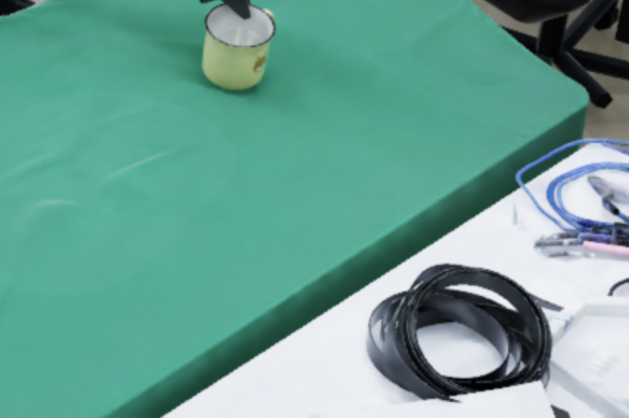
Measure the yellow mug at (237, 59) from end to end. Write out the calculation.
Physical size ~ 10.4 cm
Edges: (235, 89), (240, 17)
Size in pixels = sqrt((240 - 235)**2 + (89 - 17)**2) = 72 px
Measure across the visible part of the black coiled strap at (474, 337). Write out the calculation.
Physical size ~ 22.7 cm
Edges: (370, 320), (552, 350)
Size in pixels = sqrt((552 - 370)**2 + (350 - 320)**2) = 184 px
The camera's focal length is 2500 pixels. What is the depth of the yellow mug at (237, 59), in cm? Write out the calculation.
Depth = focal length * physical size / size in pixels = 2500 * 10.4 / 72 = 361.1 cm
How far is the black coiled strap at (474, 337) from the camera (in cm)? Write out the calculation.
Depth = focal length * physical size / size in pixels = 2500 * 22.7 / 184 = 308.4 cm
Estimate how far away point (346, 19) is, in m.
3.595
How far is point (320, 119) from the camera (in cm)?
337.7
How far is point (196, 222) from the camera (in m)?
3.124
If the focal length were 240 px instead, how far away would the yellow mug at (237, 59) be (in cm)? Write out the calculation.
Depth = focal length * physical size / size in pixels = 240 * 10.4 / 72 = 34.7 cm
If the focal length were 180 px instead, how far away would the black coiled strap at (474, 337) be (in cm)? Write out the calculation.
Depth = focal length * physical size / size in pixels = 180 * 22.7 / 184 = 22.2 cm
